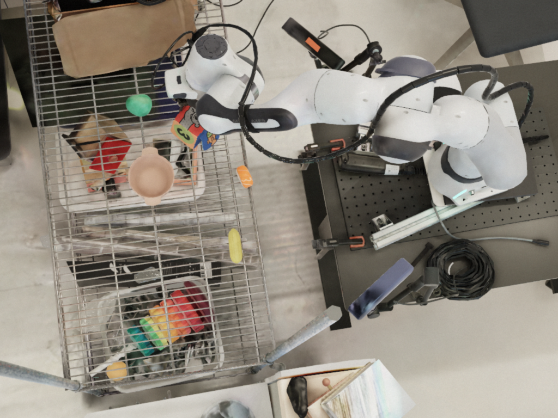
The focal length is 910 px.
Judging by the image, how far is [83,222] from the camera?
9.764 ft

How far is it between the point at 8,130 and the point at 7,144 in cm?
4.8

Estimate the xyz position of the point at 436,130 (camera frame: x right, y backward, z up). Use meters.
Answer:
(0.315, -1.830, 0.158)

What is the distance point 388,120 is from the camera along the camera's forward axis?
5.934 ft

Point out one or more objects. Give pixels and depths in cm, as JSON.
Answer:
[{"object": "pinkish-beige bowl", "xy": [150, 172], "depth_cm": 242.0}]

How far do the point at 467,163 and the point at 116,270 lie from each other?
119.3cm

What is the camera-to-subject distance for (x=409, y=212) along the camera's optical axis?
242.2 cm

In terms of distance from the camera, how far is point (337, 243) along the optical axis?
92.51 inches

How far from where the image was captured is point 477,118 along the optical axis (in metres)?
1.838

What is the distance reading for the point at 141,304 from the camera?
281.4 cm

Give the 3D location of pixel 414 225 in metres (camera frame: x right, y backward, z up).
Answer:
(0.352, -2.372, -0.043)

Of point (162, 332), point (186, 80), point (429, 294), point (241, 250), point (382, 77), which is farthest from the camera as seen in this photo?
point (162, 332)

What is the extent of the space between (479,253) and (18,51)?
1.520 meters

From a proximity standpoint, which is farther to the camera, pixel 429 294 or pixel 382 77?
pixel 429 294

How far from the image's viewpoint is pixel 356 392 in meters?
2.028

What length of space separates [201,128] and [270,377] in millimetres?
710

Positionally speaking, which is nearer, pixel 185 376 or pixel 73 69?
pixel 73 69

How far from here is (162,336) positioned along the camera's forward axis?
8.877ft
